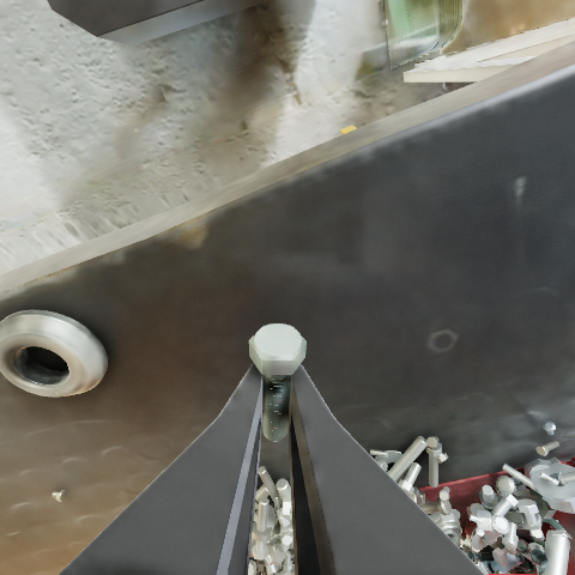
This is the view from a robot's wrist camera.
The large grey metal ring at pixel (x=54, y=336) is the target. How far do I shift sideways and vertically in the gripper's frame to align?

Left by 3.8 inches, down by 0.5 inches.

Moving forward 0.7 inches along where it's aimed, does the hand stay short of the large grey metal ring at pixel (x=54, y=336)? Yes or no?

Yes.

